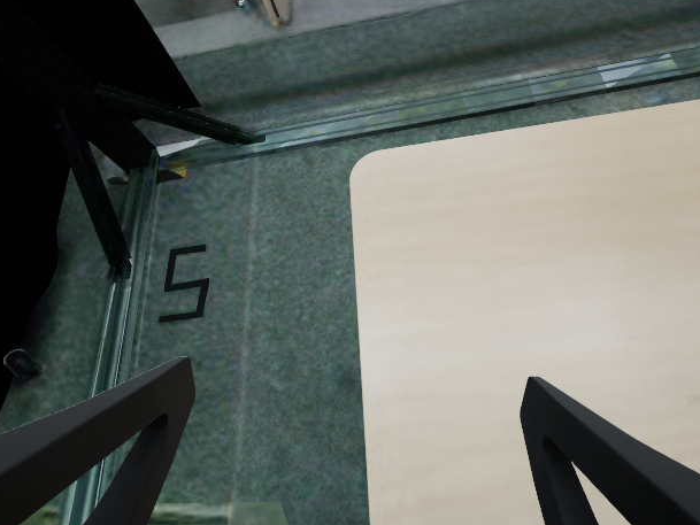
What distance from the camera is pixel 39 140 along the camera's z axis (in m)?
1.150

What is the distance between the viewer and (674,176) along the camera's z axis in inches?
11.04

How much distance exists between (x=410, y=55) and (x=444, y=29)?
0.455 ft

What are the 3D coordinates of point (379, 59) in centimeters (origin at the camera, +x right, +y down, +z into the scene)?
(9.0, -60.7, 120.0)

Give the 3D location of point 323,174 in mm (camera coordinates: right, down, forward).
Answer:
(-68, -233, 1074)

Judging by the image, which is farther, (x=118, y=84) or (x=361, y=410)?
(x=118, y=84)

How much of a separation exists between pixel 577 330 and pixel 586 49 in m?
1.129

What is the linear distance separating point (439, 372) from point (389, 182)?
14.9 cm

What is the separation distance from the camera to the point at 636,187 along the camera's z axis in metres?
0.283

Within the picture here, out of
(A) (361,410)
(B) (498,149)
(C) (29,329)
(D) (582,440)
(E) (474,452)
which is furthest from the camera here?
(C) (29,329)

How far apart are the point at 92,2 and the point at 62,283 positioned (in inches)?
26.77

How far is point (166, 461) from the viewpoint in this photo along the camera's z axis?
0.343 feet

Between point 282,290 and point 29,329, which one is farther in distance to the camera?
point 29,329

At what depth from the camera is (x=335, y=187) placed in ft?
3.446

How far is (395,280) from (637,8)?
1311 millimetres

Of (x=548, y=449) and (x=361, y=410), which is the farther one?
(x=361, y=410)

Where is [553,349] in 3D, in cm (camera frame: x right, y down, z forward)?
(12.6, 5.3, 25.4)

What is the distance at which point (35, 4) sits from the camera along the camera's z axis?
2.946ft

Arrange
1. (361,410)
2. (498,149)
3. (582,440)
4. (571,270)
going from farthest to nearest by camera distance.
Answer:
(361,410) > (498,149) > (571,270) > (582,440)

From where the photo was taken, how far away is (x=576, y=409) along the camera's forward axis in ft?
0.288

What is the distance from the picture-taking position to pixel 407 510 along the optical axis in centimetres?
23.8

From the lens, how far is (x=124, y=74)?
1067 millimetres

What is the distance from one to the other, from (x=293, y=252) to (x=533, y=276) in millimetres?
772
